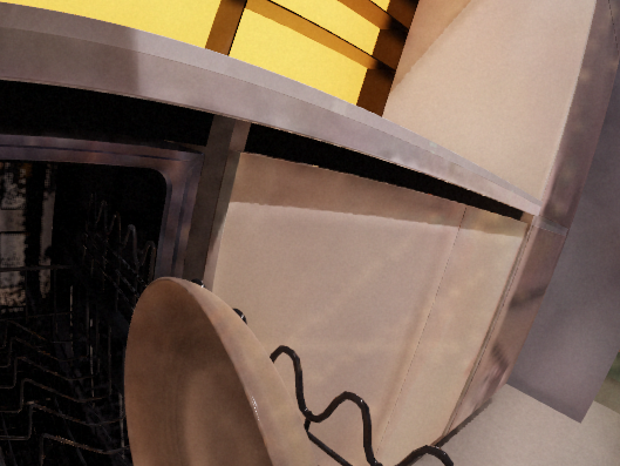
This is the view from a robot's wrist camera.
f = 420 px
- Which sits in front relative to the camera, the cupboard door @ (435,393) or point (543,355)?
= cupboard door @ (435,393)
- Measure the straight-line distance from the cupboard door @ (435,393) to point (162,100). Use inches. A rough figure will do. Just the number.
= 35
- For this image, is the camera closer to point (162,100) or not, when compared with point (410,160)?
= yes
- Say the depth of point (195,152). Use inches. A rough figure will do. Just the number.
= 14
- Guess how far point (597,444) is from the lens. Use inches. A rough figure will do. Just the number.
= 52
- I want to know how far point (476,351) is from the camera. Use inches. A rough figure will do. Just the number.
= 40
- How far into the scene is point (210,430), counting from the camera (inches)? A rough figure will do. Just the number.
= 7
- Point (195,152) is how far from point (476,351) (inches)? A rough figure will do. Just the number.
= 37
